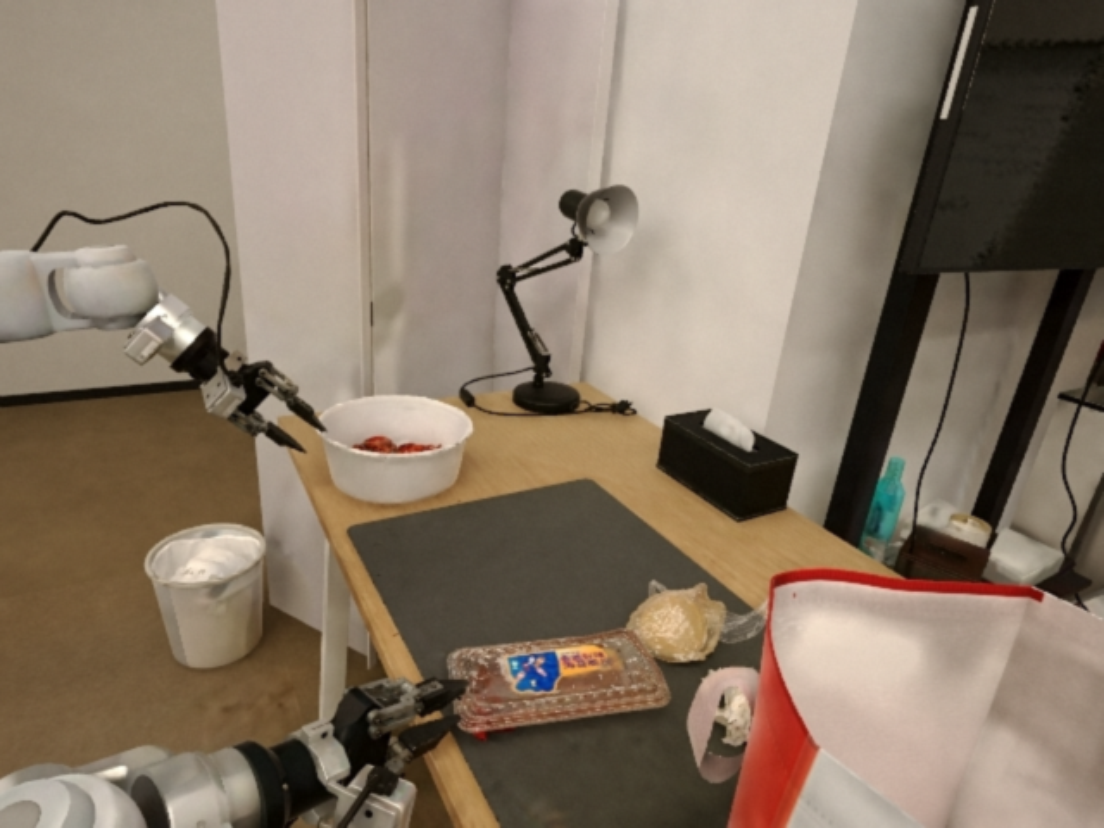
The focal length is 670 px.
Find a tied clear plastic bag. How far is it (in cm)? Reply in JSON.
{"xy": [683, 635], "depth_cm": 72.2}
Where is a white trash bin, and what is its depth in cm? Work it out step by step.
Pixel: (194, 594)
Edges: (205, 524), (205, 667)
Size in pixels = 667 - 524 = 143 px
Actual size ~ 34.7 cm
Distance from the camera = focal length * actual size / size in pixels = 670 * 34.7 / 143 = 162.6 cm
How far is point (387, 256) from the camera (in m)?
1.36
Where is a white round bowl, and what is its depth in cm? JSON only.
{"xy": [413, 425], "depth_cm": 115.0}
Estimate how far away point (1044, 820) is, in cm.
44.5
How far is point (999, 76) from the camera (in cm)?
74.4
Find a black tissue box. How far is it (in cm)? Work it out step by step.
Pixel: (701, 452)
Edges: (662, 427), (788, 499)
Size in pixels = sqrt((788 - 662)**2 + (499 - 427)**2) = 145 px
Actual size ~ 23.1 cm
Distance from the camera = focal length * actual size / size in pixels = 670 * 23.1 / 145 = 106.7 cm
